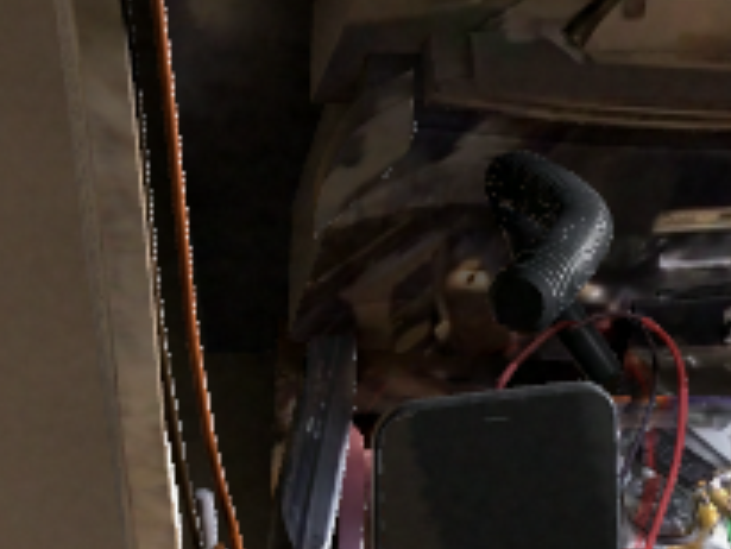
**I need to know which of pixel (115, 276) and pixel (312, 429) is farther from the camera.**
pixel (312, 429)

**For this image, determine the depth of pixel (689, 511). I need it in inches.**
31.8 in

**How far is pixel (689, 511) away from pixel (108, 197)? I need it in inches.**
14.8 in

**Is it pixel (108, 197) or pixel (604, 126) that's closer to the camera?**
pixel (108, 197)

**If I'm looking through this camera, how far away is pixel (486, 62)? I need it in inches.**
31.5 in

**Tell me if pixel (333, 122) is nearer to the camera than 70 in. Reply YES or NO.**
YES

